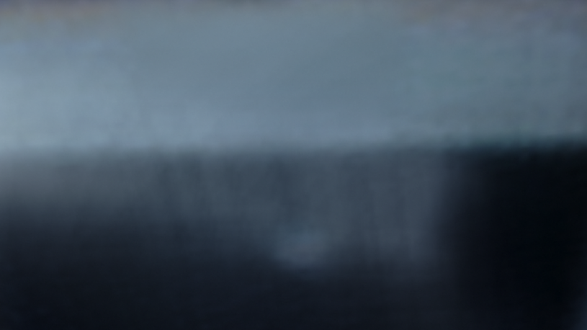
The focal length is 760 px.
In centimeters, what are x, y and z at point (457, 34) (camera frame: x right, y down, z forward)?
(1.4, -1.1, 6.7)

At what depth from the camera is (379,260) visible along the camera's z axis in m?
0.080

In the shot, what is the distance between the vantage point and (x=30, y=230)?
7.8 centimetres

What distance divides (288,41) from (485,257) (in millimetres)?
32

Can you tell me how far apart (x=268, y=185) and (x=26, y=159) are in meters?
0.024

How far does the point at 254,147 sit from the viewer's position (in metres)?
0.073

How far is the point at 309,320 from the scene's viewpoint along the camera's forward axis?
0.279 feet

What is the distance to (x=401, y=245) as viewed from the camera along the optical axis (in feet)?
0.261

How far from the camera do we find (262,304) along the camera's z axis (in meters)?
0.084

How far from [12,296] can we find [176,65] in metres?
0.034

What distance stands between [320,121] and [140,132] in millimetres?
17

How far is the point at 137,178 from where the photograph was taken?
0.075m

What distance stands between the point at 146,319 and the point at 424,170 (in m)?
0.035

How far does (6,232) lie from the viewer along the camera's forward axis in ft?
0.257

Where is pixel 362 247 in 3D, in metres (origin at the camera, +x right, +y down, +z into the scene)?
(0.007, 0.009, 0.080)

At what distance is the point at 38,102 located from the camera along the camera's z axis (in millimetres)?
70

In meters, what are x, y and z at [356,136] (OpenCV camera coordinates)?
(0.006, -0.003, 0.072)
